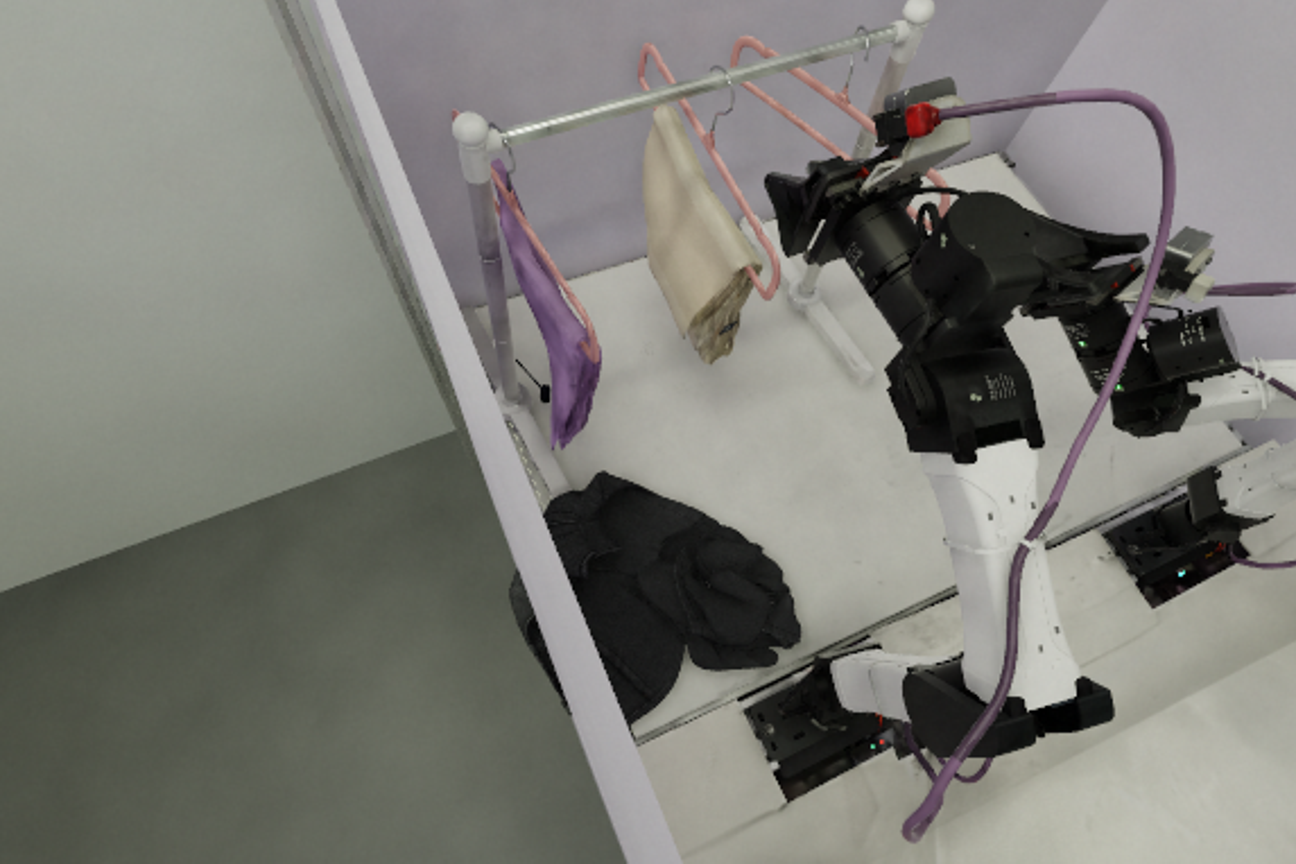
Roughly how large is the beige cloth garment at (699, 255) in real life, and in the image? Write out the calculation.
Physical span ≈ 26.7 cm
Edge pixels: (644, 145), (737, 330)
Span in pixels = √((737 − 644)² + (330 − 145)²) = 207 px
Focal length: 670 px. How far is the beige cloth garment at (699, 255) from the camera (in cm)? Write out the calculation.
Depth = focal length × physical span ÷ span in pixels = 670 × 26.7 ÷ 207 = 86.4 cm
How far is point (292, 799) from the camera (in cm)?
144.5
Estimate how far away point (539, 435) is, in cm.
101.4
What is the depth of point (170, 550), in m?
1.657
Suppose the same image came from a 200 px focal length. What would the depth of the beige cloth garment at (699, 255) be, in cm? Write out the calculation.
Depth = focal length × physical span ÷ span in pixels = 200 × 26.7 ÷ 207 = 25.8 cm
